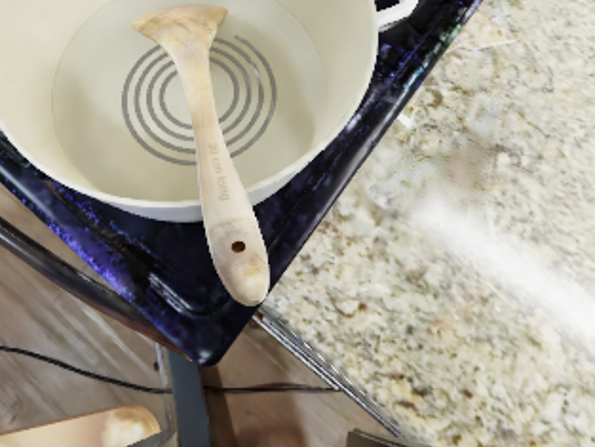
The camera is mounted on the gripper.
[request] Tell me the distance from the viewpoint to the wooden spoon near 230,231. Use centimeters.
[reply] 16.3 cm
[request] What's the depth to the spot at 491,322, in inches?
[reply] 15.9 in
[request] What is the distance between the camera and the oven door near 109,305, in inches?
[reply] 13.9 in
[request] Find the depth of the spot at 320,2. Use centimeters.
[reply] 29.3 cm
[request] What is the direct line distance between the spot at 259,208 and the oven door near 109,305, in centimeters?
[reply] 16.6 cm
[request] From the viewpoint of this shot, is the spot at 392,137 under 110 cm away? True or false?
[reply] true
